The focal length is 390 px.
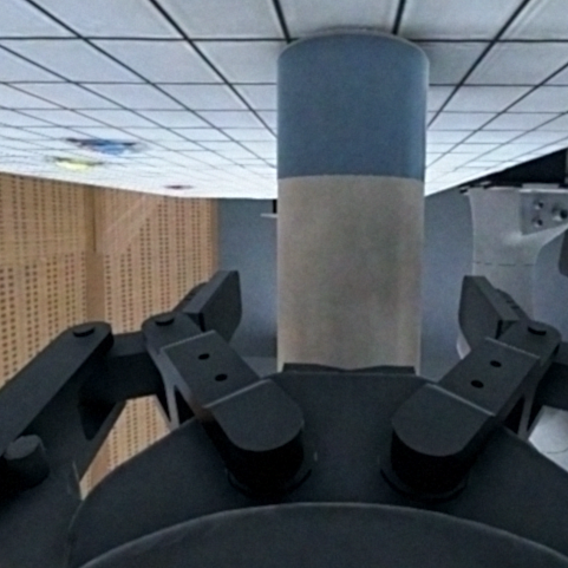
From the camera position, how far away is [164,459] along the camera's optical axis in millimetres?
72

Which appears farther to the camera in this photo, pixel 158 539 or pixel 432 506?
pixel 432 506

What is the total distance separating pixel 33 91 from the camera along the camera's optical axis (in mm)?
228

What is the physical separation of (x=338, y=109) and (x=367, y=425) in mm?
106

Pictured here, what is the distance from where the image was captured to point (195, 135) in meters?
0.321

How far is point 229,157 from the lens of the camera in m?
0.429

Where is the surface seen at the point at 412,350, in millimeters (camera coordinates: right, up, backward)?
(56, -25, -154)

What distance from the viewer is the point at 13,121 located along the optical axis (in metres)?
0.303

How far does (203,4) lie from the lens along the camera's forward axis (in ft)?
0.399

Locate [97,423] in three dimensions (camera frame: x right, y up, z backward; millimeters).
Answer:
(-43, -33, -110)

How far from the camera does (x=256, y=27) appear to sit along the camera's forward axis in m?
0.133

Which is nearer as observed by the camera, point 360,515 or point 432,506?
point 360,515

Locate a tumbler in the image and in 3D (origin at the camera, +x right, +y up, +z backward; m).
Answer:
(322, 113), at (0.017, 0.062, -0.134)

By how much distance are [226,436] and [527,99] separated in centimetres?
22.3

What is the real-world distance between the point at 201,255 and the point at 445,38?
156.9 cm

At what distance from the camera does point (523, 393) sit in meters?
0.076
